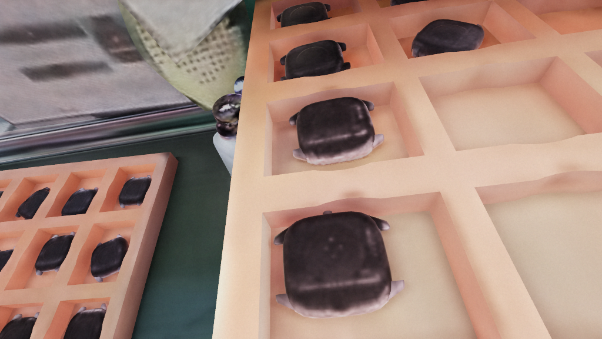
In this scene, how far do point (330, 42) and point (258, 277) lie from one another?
181 millimetres

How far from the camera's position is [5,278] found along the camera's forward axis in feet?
1.072

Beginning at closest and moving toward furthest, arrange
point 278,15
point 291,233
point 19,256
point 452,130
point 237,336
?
1. point 237,336
2. point 291,233
3. point 452,130
4. point 278,15
5. point 19,256

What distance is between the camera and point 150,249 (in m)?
0.347

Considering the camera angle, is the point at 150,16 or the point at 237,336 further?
the point at 150,16

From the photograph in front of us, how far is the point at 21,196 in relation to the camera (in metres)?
0.419

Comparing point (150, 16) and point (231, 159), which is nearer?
point (150, 16)

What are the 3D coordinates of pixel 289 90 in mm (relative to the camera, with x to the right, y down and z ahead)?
(-8, -52, 178)

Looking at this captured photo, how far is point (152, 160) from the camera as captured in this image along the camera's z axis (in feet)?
1.351

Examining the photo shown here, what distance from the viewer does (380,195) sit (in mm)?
123

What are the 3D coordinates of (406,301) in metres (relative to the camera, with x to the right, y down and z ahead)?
(0.044, 0.055, 0.114)

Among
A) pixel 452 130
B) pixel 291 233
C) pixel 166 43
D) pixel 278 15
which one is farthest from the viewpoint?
pixel 166 43

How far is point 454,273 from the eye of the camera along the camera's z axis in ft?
0.379

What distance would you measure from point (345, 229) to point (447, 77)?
11.8 centimetres

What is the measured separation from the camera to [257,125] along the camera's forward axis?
0.163 meters

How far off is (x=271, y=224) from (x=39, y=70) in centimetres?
42.3

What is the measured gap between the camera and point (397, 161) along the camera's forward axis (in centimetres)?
13.2

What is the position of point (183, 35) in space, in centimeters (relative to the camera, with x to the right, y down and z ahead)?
(-13.0, -14.9, 29.8)

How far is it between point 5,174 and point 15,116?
0.323 feet

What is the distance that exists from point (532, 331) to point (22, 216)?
23.17 inches

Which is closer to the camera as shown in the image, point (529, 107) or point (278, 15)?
point (529, 107)

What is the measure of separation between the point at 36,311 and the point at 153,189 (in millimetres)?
186

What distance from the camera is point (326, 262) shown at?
0.114 metres
